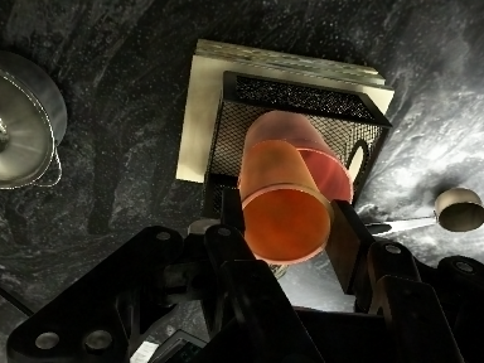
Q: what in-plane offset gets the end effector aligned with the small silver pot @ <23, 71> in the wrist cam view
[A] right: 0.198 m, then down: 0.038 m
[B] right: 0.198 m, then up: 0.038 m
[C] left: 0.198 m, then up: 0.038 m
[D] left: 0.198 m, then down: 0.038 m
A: C
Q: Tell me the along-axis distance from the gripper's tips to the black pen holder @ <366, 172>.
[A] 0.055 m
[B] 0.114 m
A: B
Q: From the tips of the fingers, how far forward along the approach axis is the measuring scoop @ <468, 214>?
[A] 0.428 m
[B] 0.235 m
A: B
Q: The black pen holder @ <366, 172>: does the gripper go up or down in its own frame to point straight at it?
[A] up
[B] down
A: B
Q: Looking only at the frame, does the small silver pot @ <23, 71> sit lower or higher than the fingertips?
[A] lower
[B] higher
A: B
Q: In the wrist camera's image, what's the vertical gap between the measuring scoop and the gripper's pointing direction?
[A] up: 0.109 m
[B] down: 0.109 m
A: B
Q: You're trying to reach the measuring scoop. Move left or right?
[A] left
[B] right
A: B
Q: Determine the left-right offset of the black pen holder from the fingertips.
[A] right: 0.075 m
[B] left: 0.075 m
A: A
